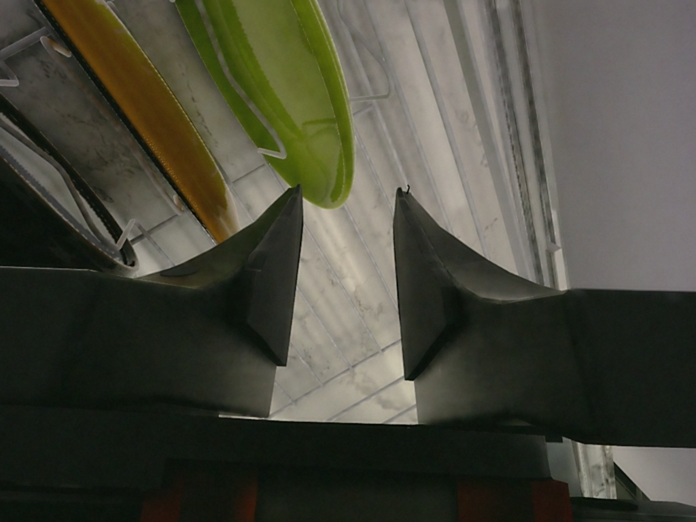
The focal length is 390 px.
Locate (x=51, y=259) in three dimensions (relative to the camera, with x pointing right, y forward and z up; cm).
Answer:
(-9.7, 12.7, 0.0)

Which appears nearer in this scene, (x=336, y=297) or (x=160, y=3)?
(x=160, y=3)

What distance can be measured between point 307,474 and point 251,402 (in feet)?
0.242

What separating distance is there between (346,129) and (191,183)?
0.178ft

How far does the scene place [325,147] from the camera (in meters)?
0.194

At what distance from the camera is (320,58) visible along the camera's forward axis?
0.379ft

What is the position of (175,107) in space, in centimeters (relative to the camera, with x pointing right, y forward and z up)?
(-5.7, 12.8, 5.1)

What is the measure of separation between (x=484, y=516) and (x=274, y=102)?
0.736 feet

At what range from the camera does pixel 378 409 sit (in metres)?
0.407

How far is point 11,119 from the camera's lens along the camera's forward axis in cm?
18.5

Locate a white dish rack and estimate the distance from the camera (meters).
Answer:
(53,53), 0.144 meters

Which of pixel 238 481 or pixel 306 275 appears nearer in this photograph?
pixel 238 481

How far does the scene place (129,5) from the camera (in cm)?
21.5

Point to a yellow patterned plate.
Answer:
[89, 37]

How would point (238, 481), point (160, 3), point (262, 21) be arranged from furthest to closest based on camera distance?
point (160, 3)
point (262, 21)
point (238, 481)

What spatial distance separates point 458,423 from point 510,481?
0.169 feet

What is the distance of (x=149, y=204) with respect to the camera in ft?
0.861

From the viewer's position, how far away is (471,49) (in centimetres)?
15.7

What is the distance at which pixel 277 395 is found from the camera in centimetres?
36.4
